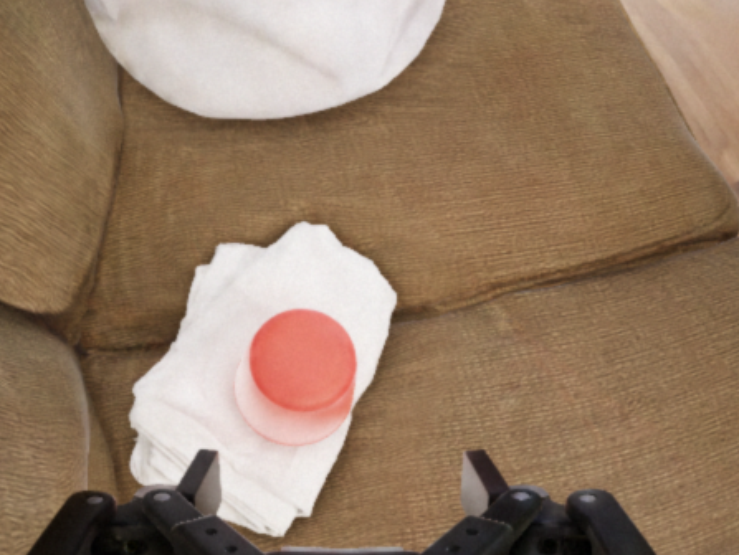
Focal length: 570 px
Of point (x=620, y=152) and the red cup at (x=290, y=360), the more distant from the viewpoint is point (x=620, y=152).
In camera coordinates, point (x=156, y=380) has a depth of 0.34 m.
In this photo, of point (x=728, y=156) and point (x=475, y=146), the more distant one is point (x=728, y=156).
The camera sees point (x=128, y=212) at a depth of 0.45 m.
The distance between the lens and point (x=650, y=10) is 1.29 m.
